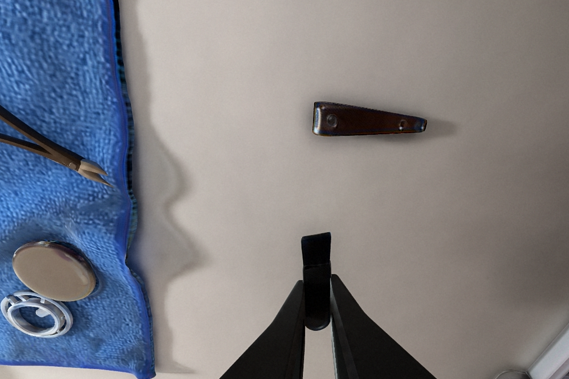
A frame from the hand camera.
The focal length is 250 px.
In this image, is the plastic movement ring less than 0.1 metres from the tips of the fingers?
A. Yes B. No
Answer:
B
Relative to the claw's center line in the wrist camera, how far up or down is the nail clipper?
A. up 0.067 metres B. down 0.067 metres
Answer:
A
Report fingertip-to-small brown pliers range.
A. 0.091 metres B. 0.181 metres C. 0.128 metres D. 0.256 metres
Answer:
C
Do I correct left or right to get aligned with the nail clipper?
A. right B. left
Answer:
A
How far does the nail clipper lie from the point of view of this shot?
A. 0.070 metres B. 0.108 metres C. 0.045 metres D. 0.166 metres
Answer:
B
